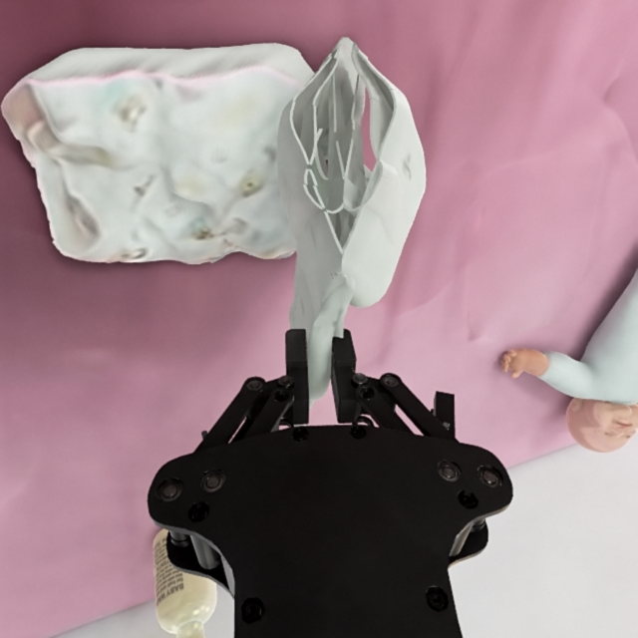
The folded printed white cloth at 124,123 is how far from the pale printed baby garment at 324,119?
[A] 31.9 cm
[B] 50.6 cm
[C] 12.6 cm
[D] 20.0 cm
[C] 12.6 cm
Is pixel 442,604 further back in the scene than the pale printed baby garment at 324,119?
[A] Yes
[B] No
[B] No
How far into the scene is the folded printed white cloth at 124,123, counting from the camera?
[A] 12.2 cm
[B] 25.8 cm
[B] 25.8 cm
Guess how far pixel 232,60 is from the lens.
[A] 17.3 cm
[B] 27.2 cm
[B] 27.2 cm
what depth is pixel 498,269 at
[A] 14.2 cm
[B] 50.2 cm
[C] 26.7 cm
[D] 94.5 cm
[B] 50.2 cm
Is it the case that pixel 526,224 is closer to the camera than pixel 538,8?
[A] Yes
[B] No
[B] No
pixel 258,325 vs pixel 548,306, which is further away
[A] pixel 548,306
[B] pixel 258,325
[A] pixel 548,306
